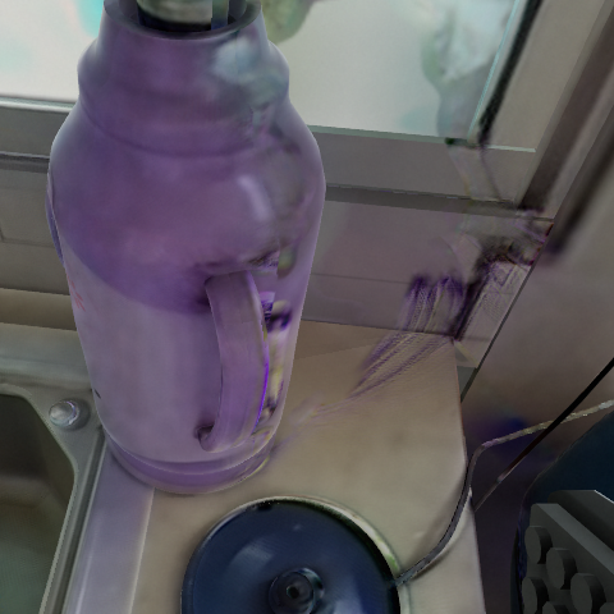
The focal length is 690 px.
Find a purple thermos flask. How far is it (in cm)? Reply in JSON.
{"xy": [174, 149], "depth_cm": 33.2}
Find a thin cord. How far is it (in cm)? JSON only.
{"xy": [521, 432], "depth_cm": 65.7}
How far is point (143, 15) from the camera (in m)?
0.32
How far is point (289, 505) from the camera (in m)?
0.55
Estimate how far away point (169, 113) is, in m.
0.32
